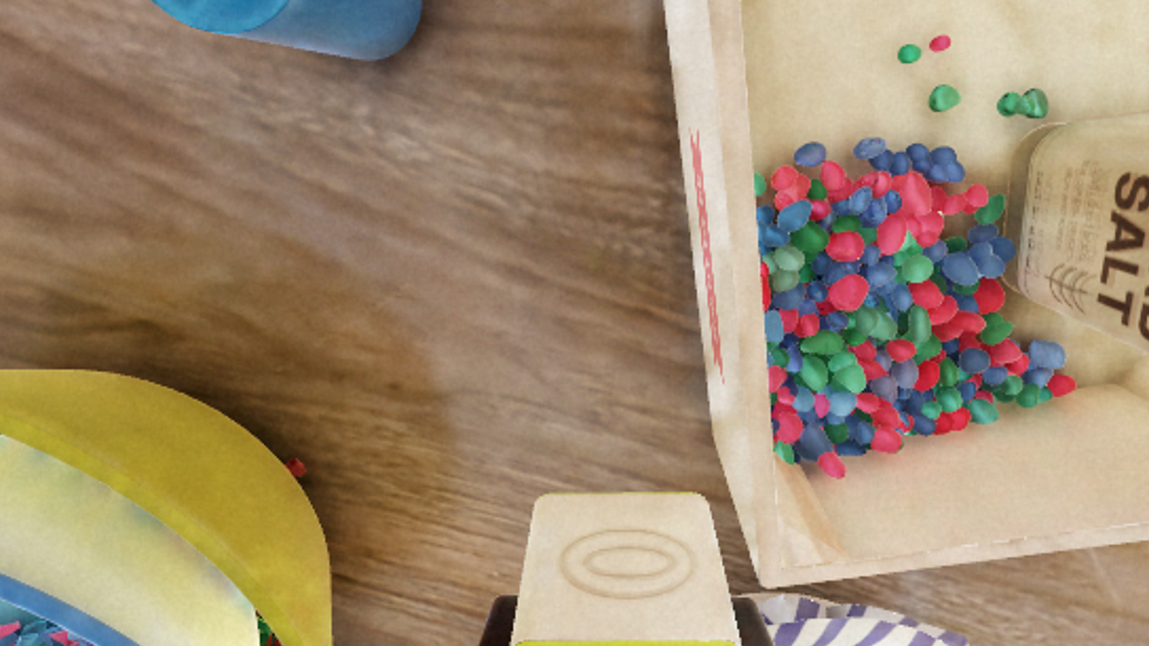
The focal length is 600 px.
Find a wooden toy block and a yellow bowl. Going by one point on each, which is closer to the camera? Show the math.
Wooden toy block: at (613, 636), depth ≈ 7.6 cm
Yellow bowl: at (138, 452), depth ≈ 12.7 cm
Comparison: 7.6 < 12.7
Closer: wooden toy block
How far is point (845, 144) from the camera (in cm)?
14.9
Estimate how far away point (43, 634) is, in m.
0.17
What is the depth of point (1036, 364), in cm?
16.4
